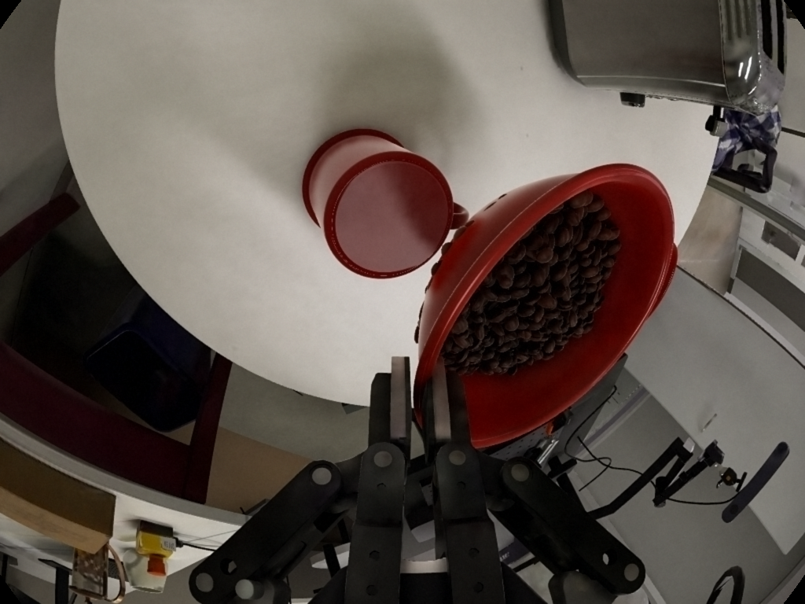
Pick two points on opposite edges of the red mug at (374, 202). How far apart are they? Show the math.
True size ~ 7.3 cm
Edge pixels: (324, 237), (432, 163)
Apparent size = sqrt((432 - 324)**2 + (237 - 163)**2) = 131 px
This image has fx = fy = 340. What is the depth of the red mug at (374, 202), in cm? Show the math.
Depth = focal length * true size / apparent size = 340 * 7.3 / 131 = 18.9 cm
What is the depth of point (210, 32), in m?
0.15
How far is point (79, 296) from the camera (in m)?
0.79
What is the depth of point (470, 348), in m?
0.17
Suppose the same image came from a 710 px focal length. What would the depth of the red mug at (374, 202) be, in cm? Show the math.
Depth = focal length * true size / apparent size = 710 * 7.3 / 131 = 39.6 cm
